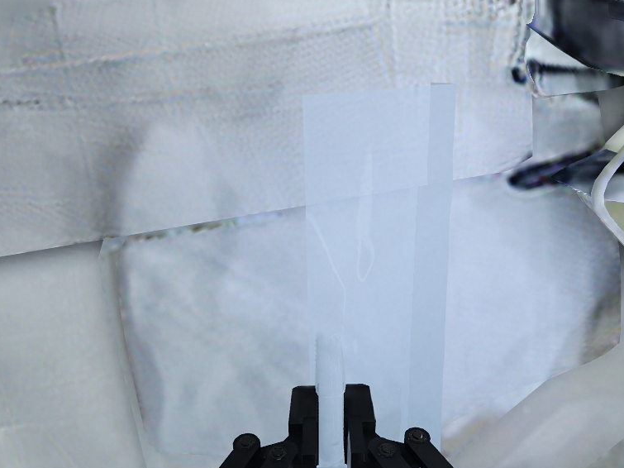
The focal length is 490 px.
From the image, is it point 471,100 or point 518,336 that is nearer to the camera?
point 471,100

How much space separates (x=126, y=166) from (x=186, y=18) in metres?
0.061

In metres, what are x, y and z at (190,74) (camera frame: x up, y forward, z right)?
(0.061, 0.192, -0.046)

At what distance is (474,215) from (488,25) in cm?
7.7

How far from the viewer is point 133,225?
206mm

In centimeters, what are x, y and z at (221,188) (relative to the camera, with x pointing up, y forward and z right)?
(1.8, 20.2, -3.6)

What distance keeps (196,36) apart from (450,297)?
0.151 m

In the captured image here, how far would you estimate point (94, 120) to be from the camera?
0.643 feet

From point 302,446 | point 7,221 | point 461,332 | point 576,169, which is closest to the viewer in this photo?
point 302,446

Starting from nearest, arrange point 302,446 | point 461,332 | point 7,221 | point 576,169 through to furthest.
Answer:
point 302,446 → point 576,169 → point 7,221 → point 461,332

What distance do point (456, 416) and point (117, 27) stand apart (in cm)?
22.3

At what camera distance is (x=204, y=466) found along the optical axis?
242mm

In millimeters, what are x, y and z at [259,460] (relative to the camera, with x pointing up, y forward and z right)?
(-62, 137, -14)

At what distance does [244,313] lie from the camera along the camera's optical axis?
22.0 centimetres

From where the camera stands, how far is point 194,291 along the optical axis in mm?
217

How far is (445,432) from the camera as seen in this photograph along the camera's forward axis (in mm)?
238

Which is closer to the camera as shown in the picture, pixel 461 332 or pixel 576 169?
pixel 576 169

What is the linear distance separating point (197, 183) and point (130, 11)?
0.067 m

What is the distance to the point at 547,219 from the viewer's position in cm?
21.3

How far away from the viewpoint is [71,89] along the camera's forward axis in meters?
0.193

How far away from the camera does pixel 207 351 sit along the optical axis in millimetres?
221

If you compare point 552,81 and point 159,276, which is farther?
point 159,276
